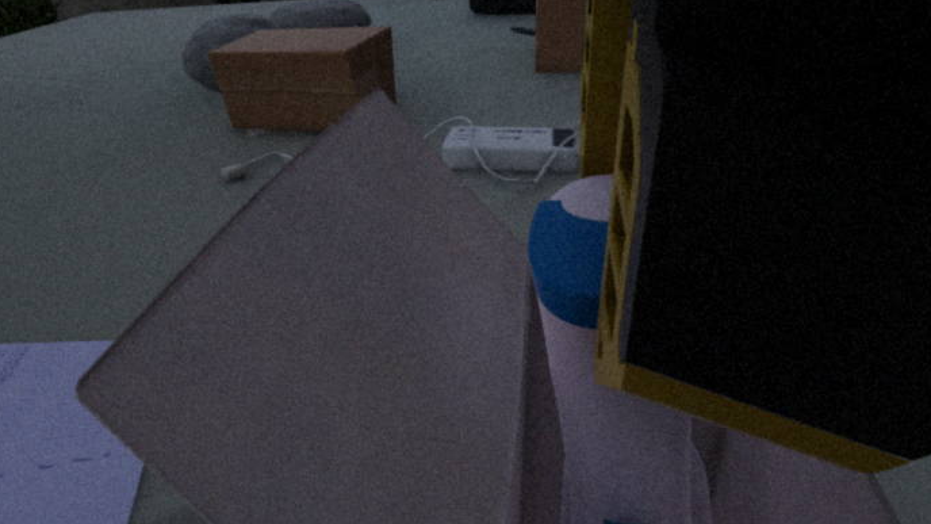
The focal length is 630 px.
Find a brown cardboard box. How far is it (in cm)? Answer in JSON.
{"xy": [301, 67], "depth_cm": 80.6}
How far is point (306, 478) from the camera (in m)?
0.086
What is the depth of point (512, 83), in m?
1.029
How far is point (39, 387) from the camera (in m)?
0.400
